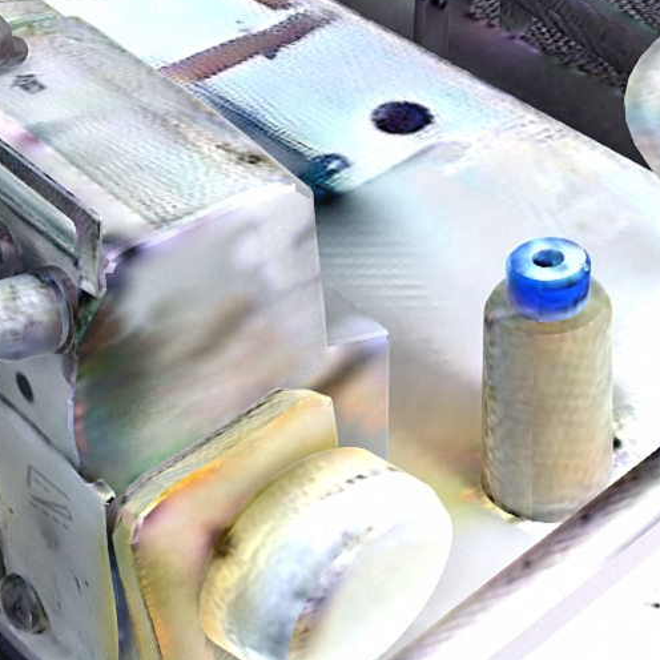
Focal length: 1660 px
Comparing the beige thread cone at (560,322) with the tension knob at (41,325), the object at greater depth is the beige thread cone.
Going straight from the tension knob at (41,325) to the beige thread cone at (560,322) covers 8.9 in.
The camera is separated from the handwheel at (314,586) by 22.0 in.
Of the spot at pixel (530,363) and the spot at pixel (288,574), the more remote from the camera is the spot at pixel (530,363).
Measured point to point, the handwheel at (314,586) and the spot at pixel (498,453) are 6.1 in apart.
